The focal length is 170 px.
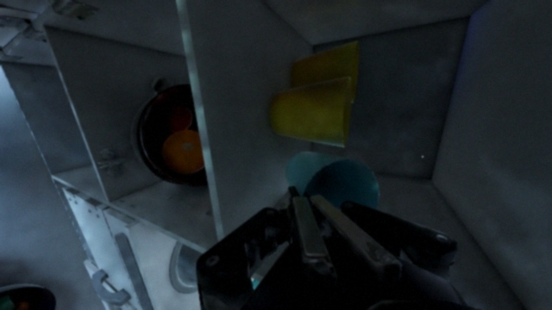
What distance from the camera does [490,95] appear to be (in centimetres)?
17.5

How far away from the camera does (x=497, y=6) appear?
0.180 metres

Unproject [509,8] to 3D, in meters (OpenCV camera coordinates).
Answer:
(0.217, -0.137, 0.163)

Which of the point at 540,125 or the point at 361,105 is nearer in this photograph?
the point at 540,125

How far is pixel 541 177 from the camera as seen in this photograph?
117 millimetres

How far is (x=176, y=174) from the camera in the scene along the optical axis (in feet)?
0.986

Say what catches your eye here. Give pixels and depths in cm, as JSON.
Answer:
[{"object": "red fruit", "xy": [183, 120], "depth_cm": 28.8}, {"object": "yellow cup", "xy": [329, 121], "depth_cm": 17.1}]

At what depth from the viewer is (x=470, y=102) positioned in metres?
0.209

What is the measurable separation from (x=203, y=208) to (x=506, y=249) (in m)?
0.303

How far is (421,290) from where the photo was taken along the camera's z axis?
65mm

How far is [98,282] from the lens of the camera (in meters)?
0.367

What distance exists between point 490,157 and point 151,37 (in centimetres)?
43.3

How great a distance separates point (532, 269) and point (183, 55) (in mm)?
513

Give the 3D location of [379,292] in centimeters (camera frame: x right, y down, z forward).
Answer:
(3.8, 5.1, 6.5)

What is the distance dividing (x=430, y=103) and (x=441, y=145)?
6.9 centimetres

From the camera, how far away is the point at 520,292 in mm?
122

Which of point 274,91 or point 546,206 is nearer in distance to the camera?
point 546,206

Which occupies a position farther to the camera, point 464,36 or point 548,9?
point 464,36
